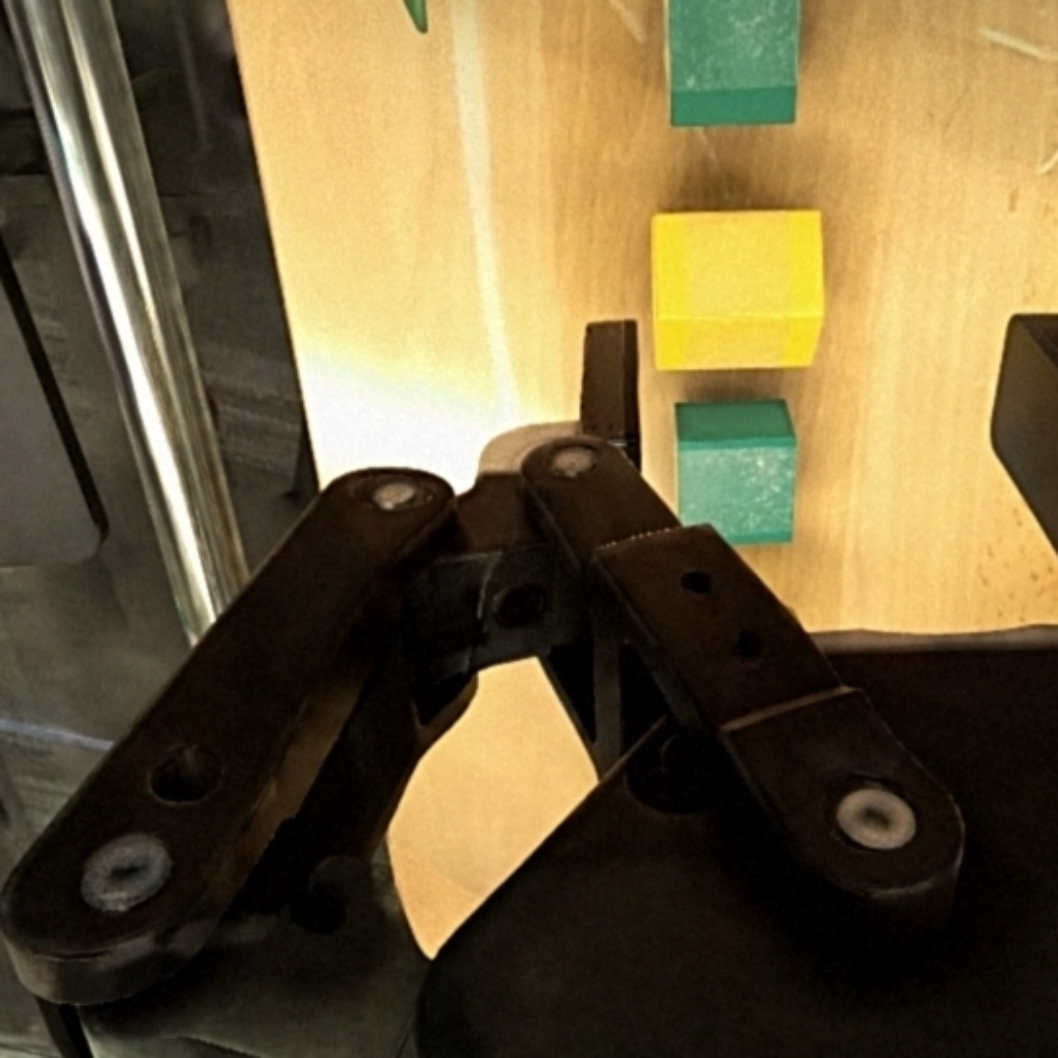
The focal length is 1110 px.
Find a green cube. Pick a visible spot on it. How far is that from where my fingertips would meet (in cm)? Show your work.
Where the fingertips would meet: at (809, 373), depth ~ 16.6 cm
Green cube: at (724, 49), depth ~ 23.0 cm
Ahead = object depth - fingertip depth = 23.0 - 16.6 = 6.4 cm
Right of the fingertips ~ -0.9 cm
Down from the fingertips ~ -7.5 cm
Straight-line distance = sqrt(ahead**2 + right**2 + down**2) = sqrt(6.4**2 + (-0.9)**2 + (-7.5)**2) = 9.9 cm
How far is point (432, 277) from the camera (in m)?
0.295
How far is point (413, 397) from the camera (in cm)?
31.3
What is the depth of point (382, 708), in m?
0.100
